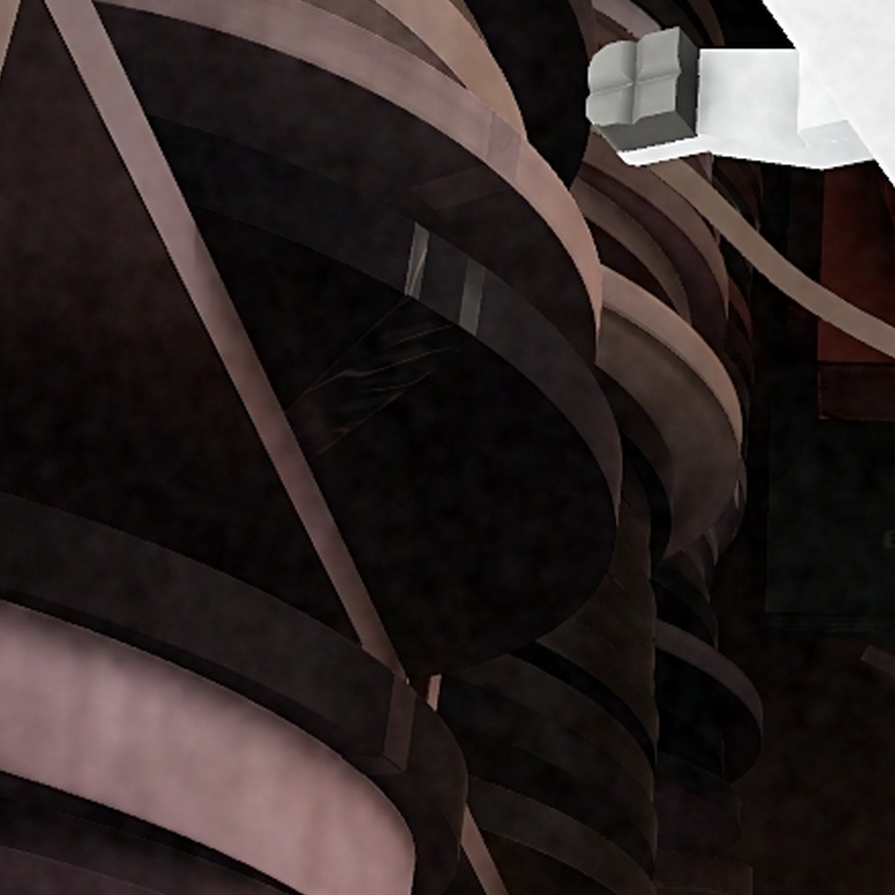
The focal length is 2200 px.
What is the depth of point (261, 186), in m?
0.58
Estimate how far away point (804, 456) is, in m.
2.04
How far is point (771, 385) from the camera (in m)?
2.09
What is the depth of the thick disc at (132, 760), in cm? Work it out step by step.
Physical size: about 4.4 cm
Endpoints: (110, 827), (165, 661)
Size in the image = sqrt((165 - 110)^2 + (827 - 661)^2) = 175 px
Depth = focal length * physical size / size in the image = 2200 * 4.4 / 175 = 55.3 cm
